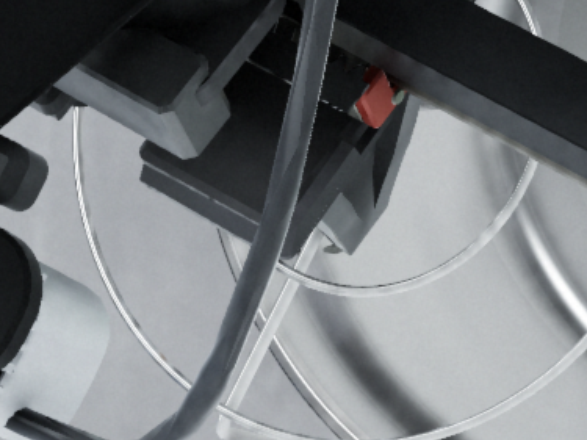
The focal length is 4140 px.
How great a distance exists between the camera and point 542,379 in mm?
636

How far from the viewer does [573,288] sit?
2.653ft

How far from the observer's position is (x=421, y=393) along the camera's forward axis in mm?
755

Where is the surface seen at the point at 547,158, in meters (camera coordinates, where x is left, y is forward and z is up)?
(-0.034, 0.563, 0.008)

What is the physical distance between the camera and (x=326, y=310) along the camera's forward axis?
75.9 centimetres

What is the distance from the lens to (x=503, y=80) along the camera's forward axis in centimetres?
55.4

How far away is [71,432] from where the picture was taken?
519 millimetres

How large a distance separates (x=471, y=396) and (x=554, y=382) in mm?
29

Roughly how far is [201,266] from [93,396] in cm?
4.3

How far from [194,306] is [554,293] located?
14.1 centimetres

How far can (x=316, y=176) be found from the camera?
57.8 cm

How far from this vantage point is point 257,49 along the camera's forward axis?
1.887ft

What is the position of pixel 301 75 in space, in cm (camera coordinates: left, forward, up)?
(-0.1, 44.3, 1.5)
